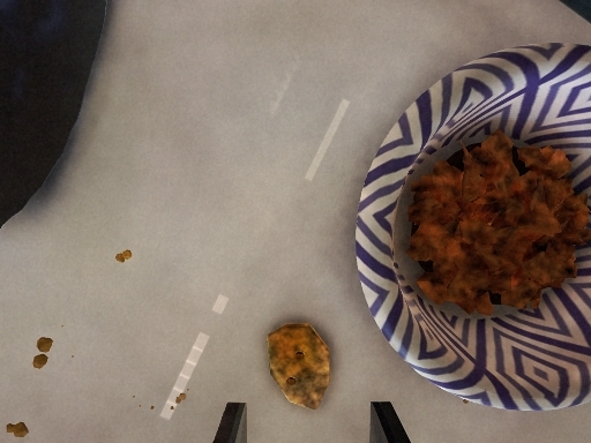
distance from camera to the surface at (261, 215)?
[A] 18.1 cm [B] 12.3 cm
[B]
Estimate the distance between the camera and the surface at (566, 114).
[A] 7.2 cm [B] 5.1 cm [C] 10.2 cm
[C]
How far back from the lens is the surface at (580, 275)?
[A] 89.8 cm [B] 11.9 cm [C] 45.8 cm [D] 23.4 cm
[B]
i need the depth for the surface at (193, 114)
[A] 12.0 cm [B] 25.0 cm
[A]
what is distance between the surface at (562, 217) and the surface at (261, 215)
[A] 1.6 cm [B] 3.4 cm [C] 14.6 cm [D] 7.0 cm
[C]
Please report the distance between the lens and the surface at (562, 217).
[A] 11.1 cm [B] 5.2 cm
[A]
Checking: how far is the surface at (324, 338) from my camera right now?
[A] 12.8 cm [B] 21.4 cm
[A]
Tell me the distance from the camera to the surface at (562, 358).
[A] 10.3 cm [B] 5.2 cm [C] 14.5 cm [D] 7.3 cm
[A]
